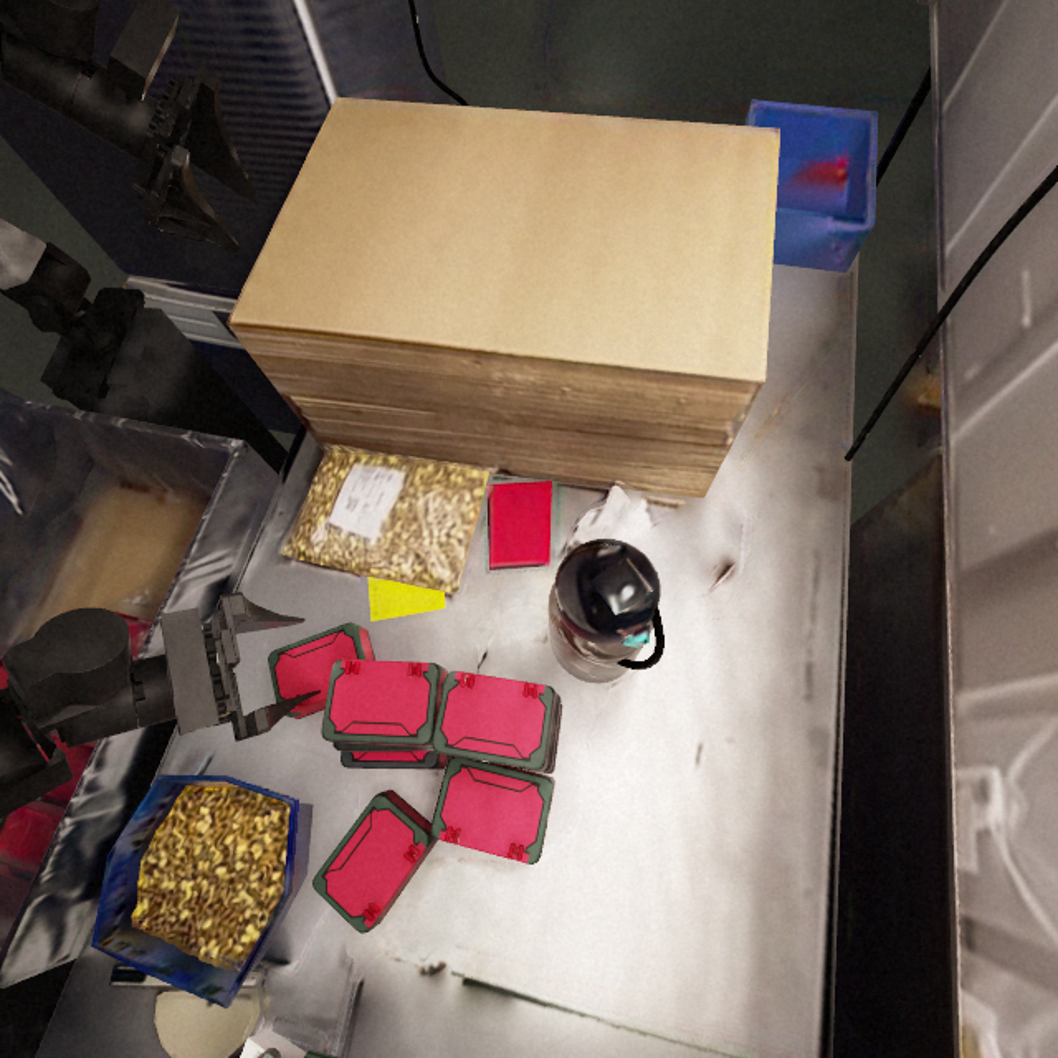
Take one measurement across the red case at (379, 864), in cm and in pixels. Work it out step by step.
Actual size ≈ 7.5 cm
Edge pixels: (343, 837), (406, 884)
Size in pixels = √((406 - 343)² + (884 - 837)²) = 79 px
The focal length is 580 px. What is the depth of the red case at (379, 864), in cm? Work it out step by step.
Distance from the camera = focal length × actual size / size in pixels = 580 × 7.5 / 79 = 55.1 cm
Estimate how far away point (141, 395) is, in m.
0.87
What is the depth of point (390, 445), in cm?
71.9
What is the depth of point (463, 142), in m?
0.64
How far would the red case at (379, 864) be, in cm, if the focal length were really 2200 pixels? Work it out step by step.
Distance from the camera = focal length × actual size / size in pixels = 2200 × 7.5 / 79 = 208.9 cm
